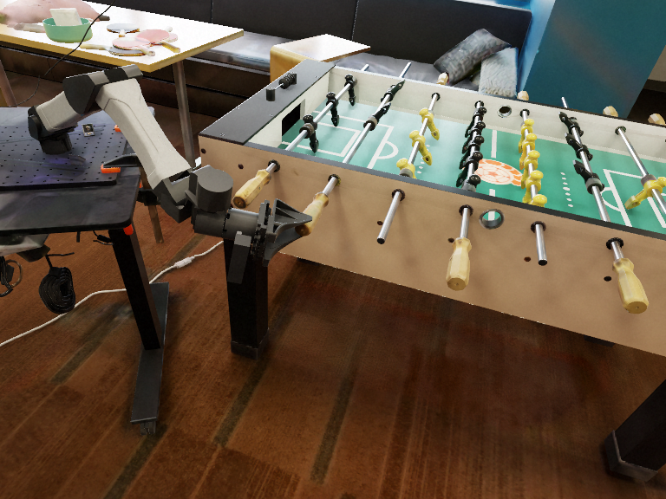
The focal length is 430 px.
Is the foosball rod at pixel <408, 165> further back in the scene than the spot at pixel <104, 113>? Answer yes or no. no
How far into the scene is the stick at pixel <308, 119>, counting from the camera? 1.18 m
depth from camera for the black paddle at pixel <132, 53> 1.71 m
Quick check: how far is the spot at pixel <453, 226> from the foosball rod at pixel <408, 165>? 0.19 m
